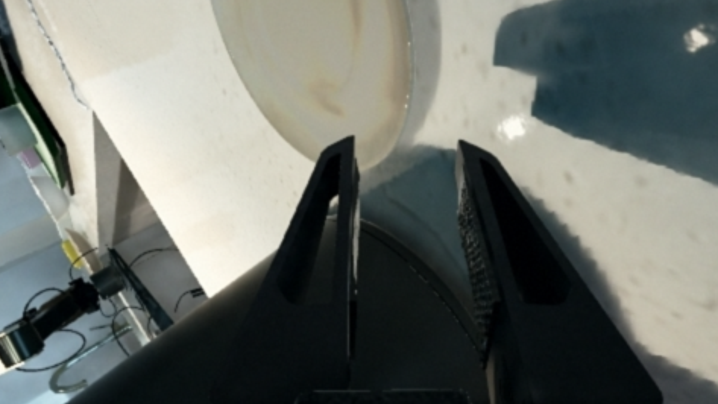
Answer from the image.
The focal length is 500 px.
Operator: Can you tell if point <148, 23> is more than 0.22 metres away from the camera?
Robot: yes
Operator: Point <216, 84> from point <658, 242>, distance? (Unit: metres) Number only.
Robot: 0.228
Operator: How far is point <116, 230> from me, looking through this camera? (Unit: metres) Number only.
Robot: 1.391
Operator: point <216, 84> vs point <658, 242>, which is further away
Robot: point <216, 84>
